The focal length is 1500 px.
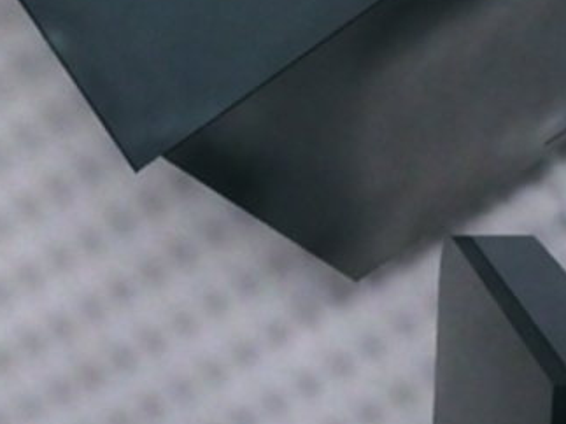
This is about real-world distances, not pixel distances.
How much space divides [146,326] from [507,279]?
20.1cm

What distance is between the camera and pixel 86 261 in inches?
11.90

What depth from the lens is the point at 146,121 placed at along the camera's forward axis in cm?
23.0

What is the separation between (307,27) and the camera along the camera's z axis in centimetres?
22.8

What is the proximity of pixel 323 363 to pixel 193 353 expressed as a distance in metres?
0.026

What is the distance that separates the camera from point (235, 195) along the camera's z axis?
0.802 ft

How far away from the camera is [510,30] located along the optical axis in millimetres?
245

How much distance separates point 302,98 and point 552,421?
0.151 m

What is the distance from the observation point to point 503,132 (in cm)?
26.3

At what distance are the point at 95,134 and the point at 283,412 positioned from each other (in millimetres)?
68

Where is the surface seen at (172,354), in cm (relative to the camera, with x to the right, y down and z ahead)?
(-2.2, 2.9, 30.3)

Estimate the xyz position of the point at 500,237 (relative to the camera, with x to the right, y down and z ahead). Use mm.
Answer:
(17, 2, 119)

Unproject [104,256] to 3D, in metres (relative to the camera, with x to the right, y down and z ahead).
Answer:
(-0.036, 0.009, 0.302)

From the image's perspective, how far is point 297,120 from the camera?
23.8cm

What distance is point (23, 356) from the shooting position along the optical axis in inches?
11.98

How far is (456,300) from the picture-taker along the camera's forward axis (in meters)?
0.117
